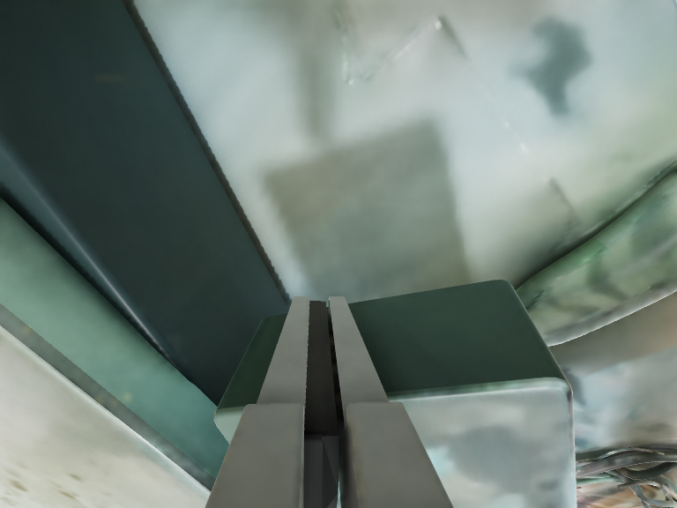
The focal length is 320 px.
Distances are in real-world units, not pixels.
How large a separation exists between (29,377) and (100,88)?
0.304ft

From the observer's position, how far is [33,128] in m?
0.09

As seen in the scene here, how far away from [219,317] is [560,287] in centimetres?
15.8

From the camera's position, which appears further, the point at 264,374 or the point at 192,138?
the point at 192,138

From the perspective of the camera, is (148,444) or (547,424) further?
(148,444)

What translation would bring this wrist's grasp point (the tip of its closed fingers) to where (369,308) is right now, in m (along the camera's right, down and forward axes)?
(0.015, -0.001, 0.018)

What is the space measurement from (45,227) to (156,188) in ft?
0.13

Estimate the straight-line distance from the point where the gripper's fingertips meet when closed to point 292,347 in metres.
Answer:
0.03

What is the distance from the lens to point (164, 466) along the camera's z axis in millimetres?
96

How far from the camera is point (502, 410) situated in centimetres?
6.7

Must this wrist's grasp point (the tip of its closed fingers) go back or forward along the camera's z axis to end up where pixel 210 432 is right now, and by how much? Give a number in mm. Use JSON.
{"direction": "forward", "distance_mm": 29}

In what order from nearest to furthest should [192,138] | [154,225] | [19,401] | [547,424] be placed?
[547,424] → [19,401] → [154,225] → [192,138]

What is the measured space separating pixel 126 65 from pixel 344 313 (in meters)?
0.13

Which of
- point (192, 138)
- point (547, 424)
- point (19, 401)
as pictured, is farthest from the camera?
point (192, 138)

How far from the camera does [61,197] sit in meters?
0.09

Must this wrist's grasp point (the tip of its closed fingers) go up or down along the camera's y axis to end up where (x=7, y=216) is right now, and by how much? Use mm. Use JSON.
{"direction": "up", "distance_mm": 27}

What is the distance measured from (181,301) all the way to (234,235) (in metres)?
0.05

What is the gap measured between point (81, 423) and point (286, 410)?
0.09 m

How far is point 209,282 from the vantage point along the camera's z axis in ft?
0.44

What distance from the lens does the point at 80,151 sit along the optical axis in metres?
0.10

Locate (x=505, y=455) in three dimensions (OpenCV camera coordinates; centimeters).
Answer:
(3.8, 4.6, 7.3)

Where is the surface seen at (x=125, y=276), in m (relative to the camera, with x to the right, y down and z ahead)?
(-0.067, 0.007, 0.100)

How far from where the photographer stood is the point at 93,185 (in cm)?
9.8

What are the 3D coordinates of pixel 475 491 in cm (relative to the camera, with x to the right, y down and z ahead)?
(3.5, 6.0, 8.1)

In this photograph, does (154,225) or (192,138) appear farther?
(192,138)

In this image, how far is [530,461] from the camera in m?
0.07

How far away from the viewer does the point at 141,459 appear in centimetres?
9.5
